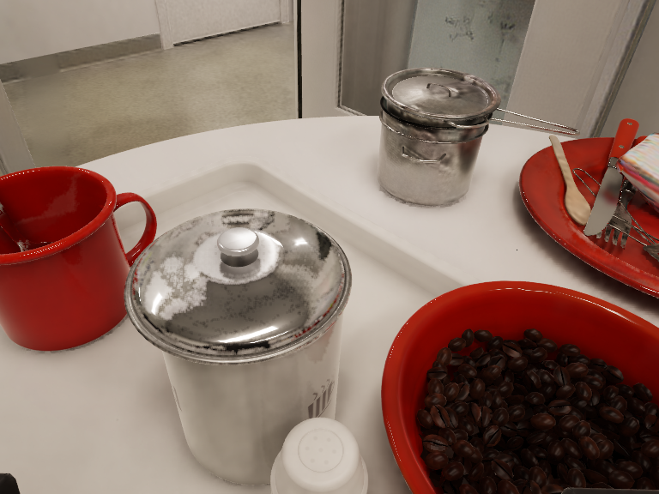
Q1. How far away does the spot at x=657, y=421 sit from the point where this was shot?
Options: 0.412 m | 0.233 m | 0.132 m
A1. 0.233 m

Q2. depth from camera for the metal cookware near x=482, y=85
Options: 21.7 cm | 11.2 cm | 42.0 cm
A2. 42.0 cm

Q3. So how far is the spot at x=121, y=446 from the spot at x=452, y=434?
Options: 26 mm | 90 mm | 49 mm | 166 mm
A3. 166 mm

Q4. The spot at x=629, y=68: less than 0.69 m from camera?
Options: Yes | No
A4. No

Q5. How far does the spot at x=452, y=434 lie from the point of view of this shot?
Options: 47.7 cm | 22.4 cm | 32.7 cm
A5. 22.4 cm

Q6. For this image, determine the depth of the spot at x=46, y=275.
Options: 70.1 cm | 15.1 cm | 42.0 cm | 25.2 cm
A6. 25.2 cm

